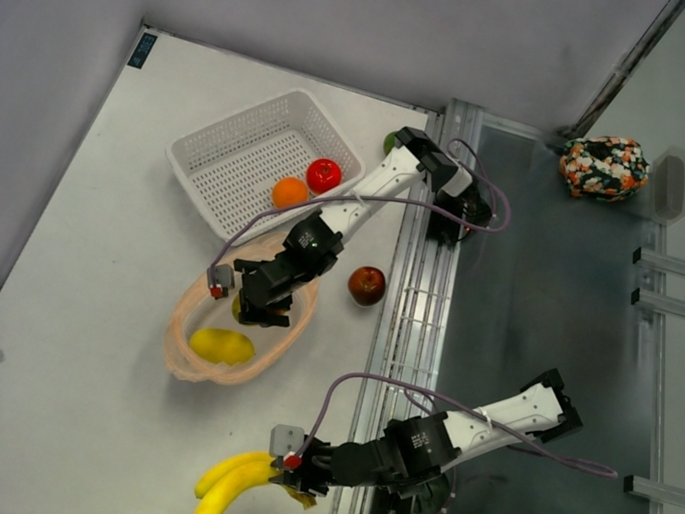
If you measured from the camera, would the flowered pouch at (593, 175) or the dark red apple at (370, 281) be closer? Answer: the dark red apple
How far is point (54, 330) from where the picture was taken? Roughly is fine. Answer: 1.3 m
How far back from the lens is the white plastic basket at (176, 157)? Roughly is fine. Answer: 1.4 m
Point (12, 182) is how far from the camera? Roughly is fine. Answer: 1.3 m
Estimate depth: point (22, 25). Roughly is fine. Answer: 1.2 m
